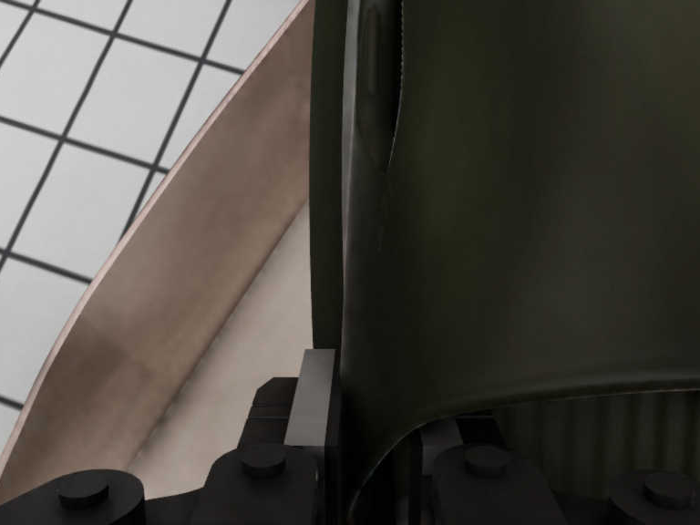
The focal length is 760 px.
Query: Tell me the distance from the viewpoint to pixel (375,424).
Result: 9.8 cm
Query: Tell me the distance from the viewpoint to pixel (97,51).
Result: 29.8 cm
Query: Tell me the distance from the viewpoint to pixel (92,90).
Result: 29.3 cm
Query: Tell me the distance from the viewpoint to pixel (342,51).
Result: 13.5 cm
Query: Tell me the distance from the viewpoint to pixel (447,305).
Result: 9.3 cm
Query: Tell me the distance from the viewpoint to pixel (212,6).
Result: 30.2 cm
